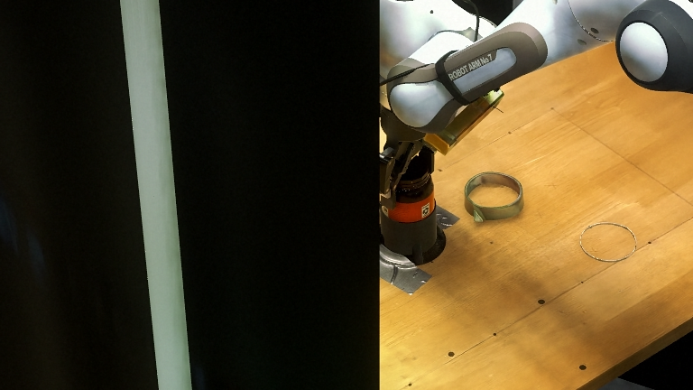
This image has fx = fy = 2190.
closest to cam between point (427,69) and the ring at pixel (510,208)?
point (427,69)
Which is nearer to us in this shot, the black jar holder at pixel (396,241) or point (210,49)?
point (210,49)
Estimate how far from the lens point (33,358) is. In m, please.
2.49
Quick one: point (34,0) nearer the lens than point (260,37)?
No.
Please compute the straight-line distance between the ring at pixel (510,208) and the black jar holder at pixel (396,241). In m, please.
0.18
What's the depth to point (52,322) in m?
2.38
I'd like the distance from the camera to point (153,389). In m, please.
2.23
